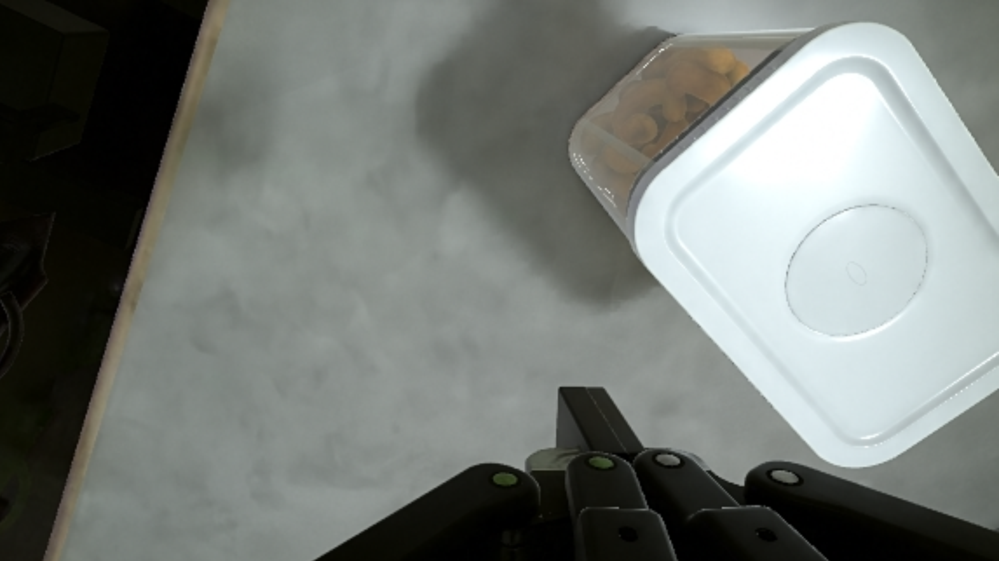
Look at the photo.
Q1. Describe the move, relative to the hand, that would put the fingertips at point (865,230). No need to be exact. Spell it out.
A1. Eleven centimetres to the right, three centimetres up, eight centimetres forward.

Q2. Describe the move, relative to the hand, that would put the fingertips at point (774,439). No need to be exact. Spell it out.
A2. Nineteen centimetres to the right, fourteen centimetres down, twenty-seven centimetres forward.

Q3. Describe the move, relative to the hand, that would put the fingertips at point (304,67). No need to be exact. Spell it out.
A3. Eleven centimetres to the left, ten centimetres up, twenty-three centimetres forward.

